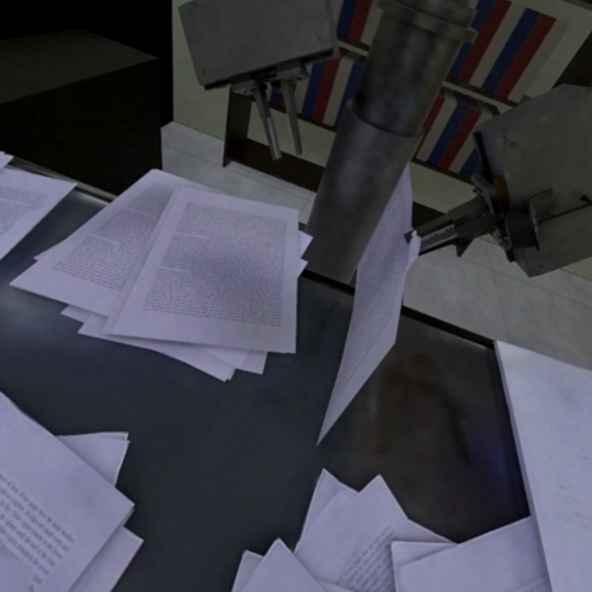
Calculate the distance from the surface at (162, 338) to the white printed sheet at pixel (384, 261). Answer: Around 27.4 cm.
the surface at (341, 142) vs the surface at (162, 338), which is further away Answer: The surface at (341, 142).
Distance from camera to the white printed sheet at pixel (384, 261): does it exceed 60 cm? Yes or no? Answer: No.
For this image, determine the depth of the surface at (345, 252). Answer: Around 74.3 cm.
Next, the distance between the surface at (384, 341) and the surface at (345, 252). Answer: Around 50.4 cm.
